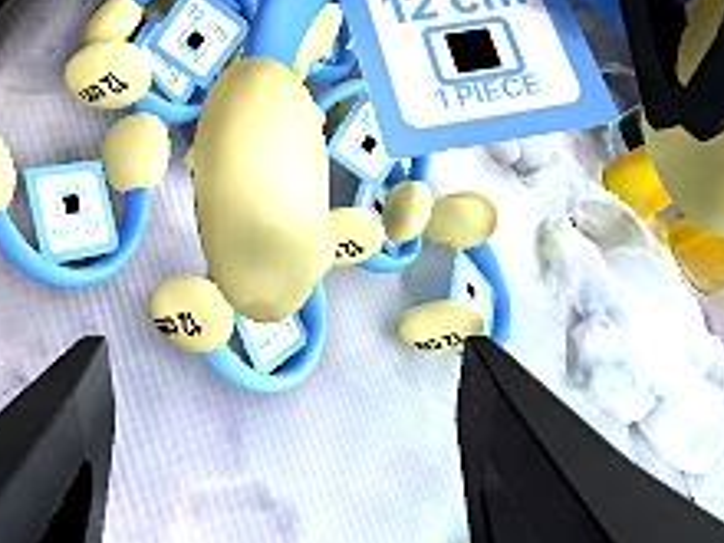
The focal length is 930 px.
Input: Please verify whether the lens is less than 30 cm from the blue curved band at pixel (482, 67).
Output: yes
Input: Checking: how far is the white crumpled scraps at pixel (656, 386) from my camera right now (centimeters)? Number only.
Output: 67.2
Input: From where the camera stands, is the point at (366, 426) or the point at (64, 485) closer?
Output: point at (64, 485)
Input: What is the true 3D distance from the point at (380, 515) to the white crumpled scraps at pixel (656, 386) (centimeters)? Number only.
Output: 25.5
